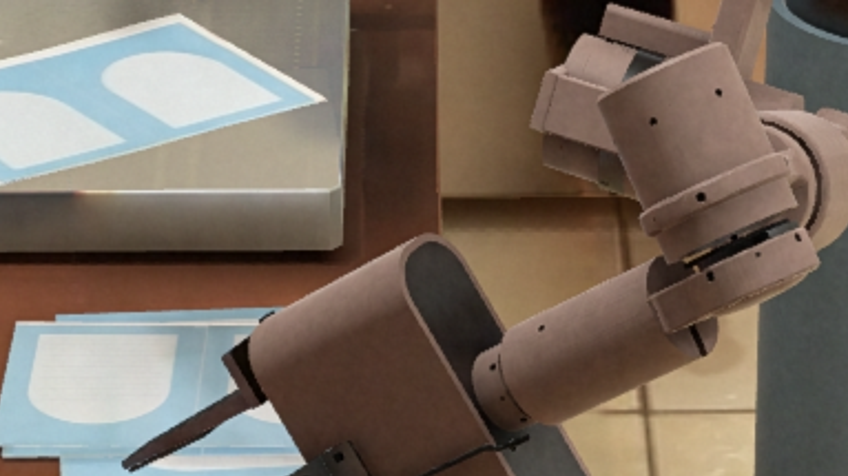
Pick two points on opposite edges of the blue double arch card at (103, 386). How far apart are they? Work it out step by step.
Real span ≈ 9.8 cm
Endpoints: (2, 386), (198, 386)
Span in the image = 198 − 2 = 196 px
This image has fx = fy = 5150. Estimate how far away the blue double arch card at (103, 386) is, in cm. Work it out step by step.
Depth = focal length × real span ÷ span in the image = 5150 × 9.8 ÷ 196 = 257.5 cm
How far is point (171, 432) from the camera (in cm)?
230.9
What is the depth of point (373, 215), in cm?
276.2
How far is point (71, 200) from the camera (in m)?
2.689
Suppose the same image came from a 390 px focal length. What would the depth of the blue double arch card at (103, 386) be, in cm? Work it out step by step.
Depth = focal length × real span ÷ span in the image = 390 × 9.8 ÷ 196 = 19.5 cm
